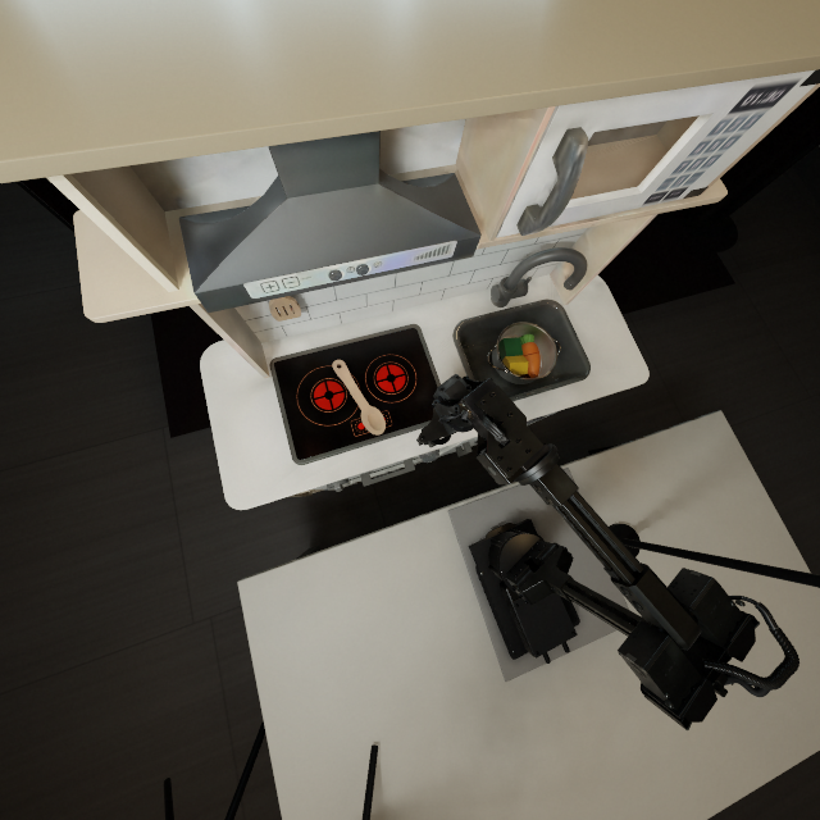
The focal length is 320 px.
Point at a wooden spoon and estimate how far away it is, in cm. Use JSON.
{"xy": [378, 423], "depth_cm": 54.3}
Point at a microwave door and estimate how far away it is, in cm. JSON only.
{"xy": [625, 159], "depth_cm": 30.8}
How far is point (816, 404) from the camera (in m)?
1.309
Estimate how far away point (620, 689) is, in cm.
59.4
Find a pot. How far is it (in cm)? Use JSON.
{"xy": [515, 331], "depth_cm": 65.9}
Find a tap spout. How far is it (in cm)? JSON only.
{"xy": [550, 256], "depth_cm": 50.7}
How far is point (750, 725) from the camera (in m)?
0.600
